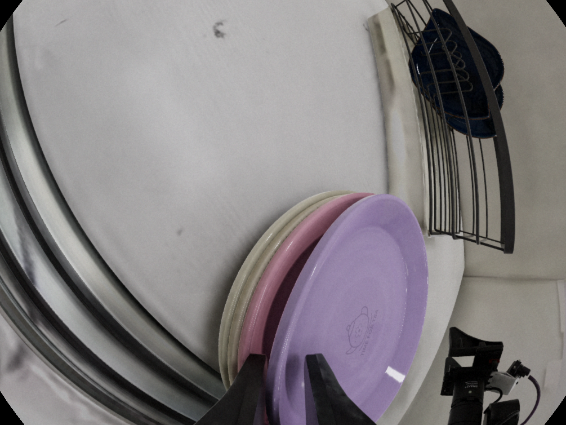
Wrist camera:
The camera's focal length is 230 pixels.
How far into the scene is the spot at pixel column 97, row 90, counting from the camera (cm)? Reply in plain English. The spot at pixel column 97, row 90 has a depth from the camera of 8.8 cm.
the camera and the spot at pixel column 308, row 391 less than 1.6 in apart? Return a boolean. false
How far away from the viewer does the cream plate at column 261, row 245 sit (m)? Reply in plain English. In this image, the depth of the cream plate at column 261, row 245 is roughly 0.116 m.
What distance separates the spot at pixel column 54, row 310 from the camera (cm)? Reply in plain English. The spot at pixel column 54, row 310 lies at roughly 7.8 cm from the camera.
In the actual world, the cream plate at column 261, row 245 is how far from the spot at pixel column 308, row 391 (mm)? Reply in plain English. The cream plate at column 261, row 245 and the spot at pixel column 308, row 391 sit about 75 mm from each other.
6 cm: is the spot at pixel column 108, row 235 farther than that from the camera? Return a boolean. true
